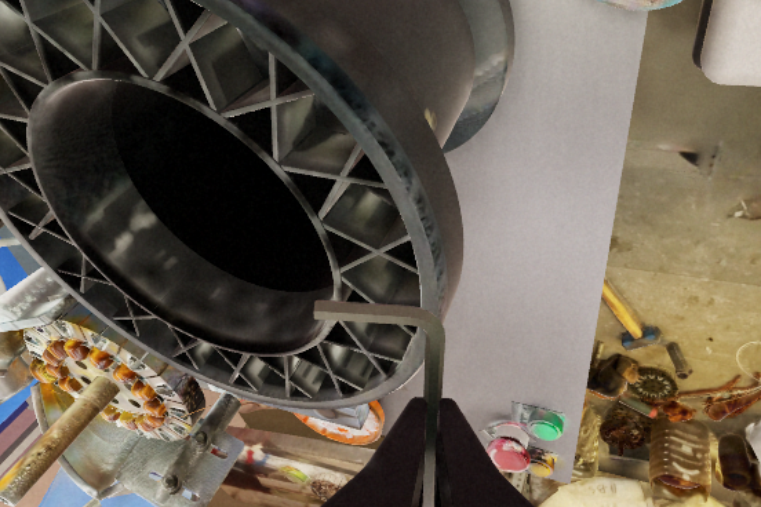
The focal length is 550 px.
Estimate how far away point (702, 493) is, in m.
1.54
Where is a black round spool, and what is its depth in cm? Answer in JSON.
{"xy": [207, 170], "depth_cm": 23.1}
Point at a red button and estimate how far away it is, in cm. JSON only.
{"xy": [509, 459], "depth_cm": 46.4}
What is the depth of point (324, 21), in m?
0.12
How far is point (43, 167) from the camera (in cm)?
16.7
